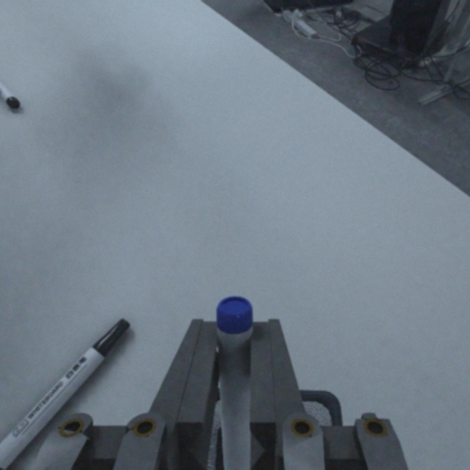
Measured from the fingertips, the black mesh pen holder at (333,405) is 7.9 centimeters away.
